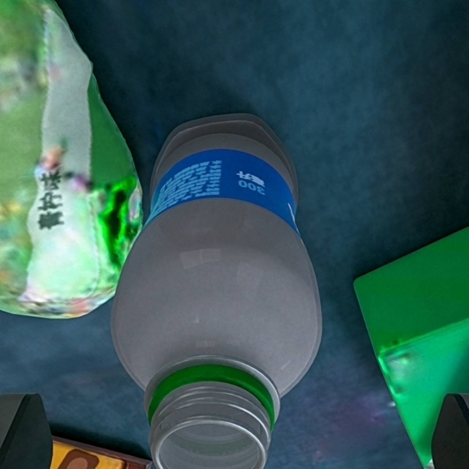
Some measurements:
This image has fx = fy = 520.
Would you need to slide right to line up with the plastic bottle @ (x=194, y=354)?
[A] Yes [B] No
B
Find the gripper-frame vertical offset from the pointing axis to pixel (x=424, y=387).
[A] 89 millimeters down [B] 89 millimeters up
A
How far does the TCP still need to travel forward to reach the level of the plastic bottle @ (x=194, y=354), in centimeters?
0.8 centimeters
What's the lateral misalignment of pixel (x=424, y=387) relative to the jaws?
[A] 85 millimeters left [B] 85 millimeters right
B
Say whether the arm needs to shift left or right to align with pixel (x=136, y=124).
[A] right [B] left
B
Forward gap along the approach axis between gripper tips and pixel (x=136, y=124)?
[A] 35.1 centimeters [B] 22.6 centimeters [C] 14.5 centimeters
C
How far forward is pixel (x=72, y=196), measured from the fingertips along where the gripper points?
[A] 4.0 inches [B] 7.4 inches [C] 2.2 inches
A
